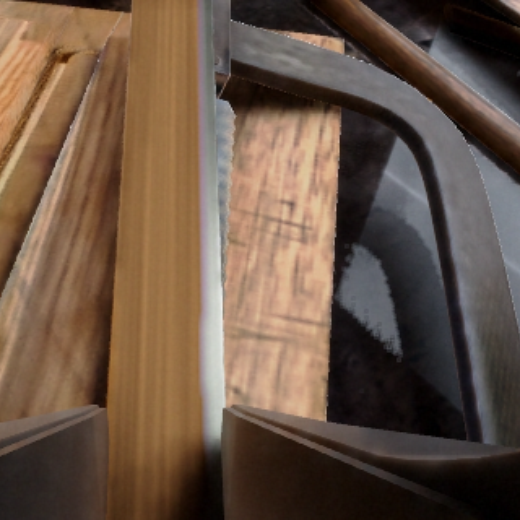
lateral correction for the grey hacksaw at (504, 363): 97 mm right.
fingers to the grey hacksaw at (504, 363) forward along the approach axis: 75 mm.
